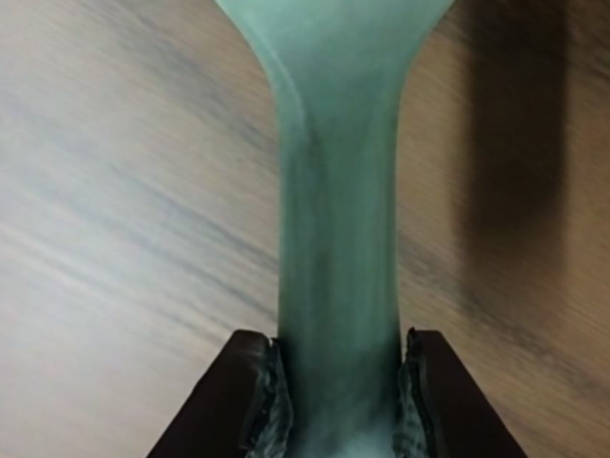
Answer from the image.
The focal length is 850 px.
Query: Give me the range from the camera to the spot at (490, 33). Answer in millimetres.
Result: 153 millimetres
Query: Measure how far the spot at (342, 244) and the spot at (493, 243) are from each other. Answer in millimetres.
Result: 94 millimetres
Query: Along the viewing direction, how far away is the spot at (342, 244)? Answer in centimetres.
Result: 8.8 centimetres
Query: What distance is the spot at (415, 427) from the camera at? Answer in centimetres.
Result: 8.6 centimetres
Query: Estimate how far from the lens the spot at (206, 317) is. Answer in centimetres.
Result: 18.7 centimetres
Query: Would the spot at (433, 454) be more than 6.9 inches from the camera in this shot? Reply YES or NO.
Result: NO
